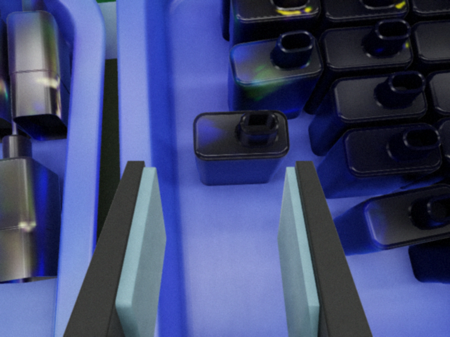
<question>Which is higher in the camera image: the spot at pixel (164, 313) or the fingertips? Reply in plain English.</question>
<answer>The fingertips are higher in the camera image.</answer>
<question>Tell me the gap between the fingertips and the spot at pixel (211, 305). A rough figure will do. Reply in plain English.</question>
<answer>Distance from the fingertips to the spot at pixel (211, 305): 13 cm.</answer>
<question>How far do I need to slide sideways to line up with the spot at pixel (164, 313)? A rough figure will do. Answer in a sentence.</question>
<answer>The lateral shift required before the jaws line up with the spot at pixel (164, 313) is 3 cm to the left.</answer>
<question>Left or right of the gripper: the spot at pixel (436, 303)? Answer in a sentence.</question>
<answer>The spot at pixel (436, 303) is positioned to the gripper's right.</answer>
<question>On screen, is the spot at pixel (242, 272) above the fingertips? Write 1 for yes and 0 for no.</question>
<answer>0.</answer>
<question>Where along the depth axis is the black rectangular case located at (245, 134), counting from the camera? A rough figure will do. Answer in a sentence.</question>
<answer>The camera sees the black rectangular case located at (245, 134) at a depth of 18 cm.</answer>
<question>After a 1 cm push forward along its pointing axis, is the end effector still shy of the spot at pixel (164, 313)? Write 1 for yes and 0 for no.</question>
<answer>1</answer>
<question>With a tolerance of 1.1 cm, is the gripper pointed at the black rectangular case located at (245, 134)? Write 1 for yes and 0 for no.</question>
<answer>0</answer>
